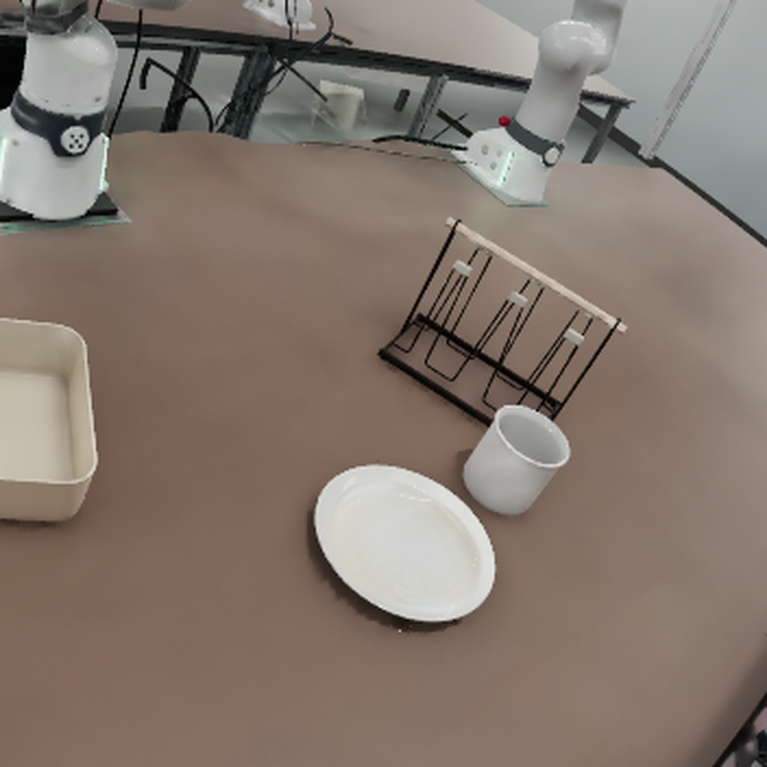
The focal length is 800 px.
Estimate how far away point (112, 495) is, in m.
0.675
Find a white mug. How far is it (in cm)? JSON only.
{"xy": [508, 449], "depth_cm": 79.3}
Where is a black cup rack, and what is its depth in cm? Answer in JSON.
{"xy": [491, 391], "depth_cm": 101.1}
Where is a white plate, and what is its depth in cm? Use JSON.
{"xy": [375, 519], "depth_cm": 75.5}
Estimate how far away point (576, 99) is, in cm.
150.6
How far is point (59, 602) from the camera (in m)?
0.571
